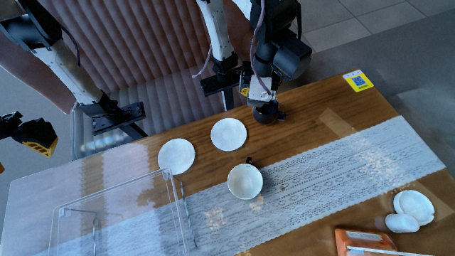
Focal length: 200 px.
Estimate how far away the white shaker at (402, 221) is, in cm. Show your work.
Actual size ≈ 4.9 cm
Endpoints: (402, 214), (402, 232)
Size in pixels = 232 - 214 = 18 px
Depth = focal length * actual size / size in pixels = 200 * 4.9 / 18 = 54.4 cm
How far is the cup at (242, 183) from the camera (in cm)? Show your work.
Actual size ≈ 10.6 cm
Endpoints: (231, 192), (259, 170)
Size in pixels = sqrt((259 - 231)^2 + (192 - 170)^2) = 36 px
Depth = focal length * actual size / size in pixels = 200 * 10.6 / 36 = 58.9 cm
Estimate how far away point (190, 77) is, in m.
1.300
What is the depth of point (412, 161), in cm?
63.6
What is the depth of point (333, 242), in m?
0.560
